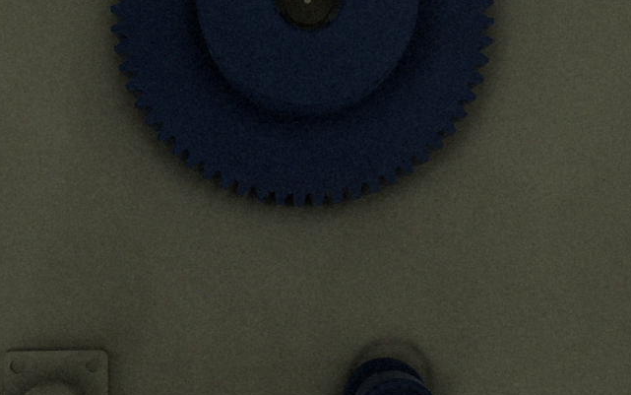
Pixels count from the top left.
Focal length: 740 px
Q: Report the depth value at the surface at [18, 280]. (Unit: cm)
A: 12.6 cm, roughly.
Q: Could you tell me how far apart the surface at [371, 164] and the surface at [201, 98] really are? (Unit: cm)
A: Estimated: 2.9 cm.
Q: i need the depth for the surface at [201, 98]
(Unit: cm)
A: That's 11.9 cm.
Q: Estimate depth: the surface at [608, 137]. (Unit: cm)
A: About 13.3 cm.
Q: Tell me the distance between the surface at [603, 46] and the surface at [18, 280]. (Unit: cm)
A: About 11.1 cm apart.
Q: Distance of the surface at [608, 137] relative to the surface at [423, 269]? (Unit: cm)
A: I'd say 4.1 cm.
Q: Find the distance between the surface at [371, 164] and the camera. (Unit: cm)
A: Its depth is about 12.1 cm.
